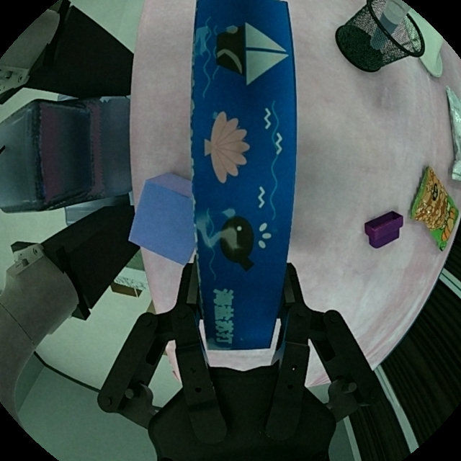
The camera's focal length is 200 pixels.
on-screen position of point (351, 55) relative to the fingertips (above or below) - above
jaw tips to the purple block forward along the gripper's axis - 93 millimetres
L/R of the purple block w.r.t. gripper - right
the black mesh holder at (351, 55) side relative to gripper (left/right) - right
